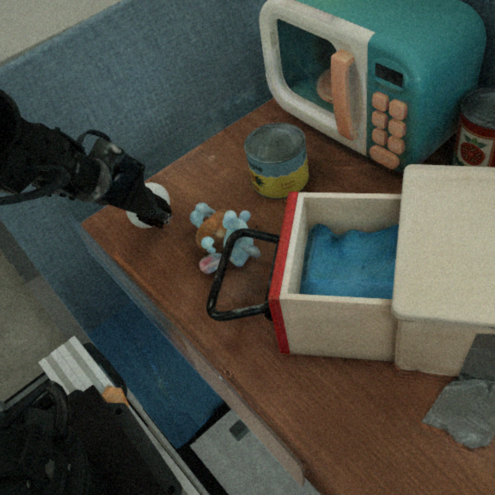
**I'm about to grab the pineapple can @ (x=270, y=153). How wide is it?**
roughly 6.1 cm

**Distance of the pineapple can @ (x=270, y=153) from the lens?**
roughly 56.9 cm

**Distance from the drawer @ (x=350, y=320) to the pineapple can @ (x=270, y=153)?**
roughly 22.1 cm

